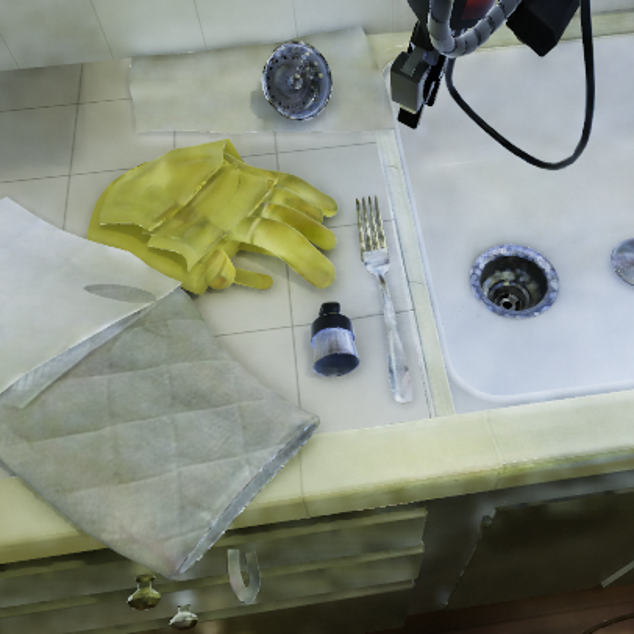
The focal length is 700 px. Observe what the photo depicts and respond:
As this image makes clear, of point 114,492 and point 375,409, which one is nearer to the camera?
point 114,492

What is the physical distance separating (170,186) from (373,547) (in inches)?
16.07

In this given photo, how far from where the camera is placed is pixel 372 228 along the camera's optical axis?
2.225 feet

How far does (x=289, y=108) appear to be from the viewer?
77.4 cm

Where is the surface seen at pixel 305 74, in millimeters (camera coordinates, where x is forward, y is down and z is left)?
(773, -269, 11)

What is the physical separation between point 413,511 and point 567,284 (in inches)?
15.17

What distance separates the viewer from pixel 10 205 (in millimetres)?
740

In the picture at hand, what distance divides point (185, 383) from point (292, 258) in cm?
14.8

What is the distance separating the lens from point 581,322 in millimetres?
827

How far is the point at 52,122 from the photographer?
0.805m

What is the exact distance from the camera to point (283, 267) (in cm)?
67.9

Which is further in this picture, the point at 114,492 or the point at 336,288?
the point at 336,288

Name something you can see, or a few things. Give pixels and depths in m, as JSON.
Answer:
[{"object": "yellow gloves", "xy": [211, 219], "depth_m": 0.656}, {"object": "grey oven mitt", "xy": [161, 483], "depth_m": 0.536}, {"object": "cabinet door", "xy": [616, 539], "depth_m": 0.892}, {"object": "round metal strainer", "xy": [289, 83], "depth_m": 0.759}]

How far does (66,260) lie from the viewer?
0.687 m

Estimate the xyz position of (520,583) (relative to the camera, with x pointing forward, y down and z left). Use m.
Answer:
(1.106, 0.429, -0.331)

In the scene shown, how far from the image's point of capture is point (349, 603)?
90.3cm

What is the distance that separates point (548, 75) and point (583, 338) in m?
0.345
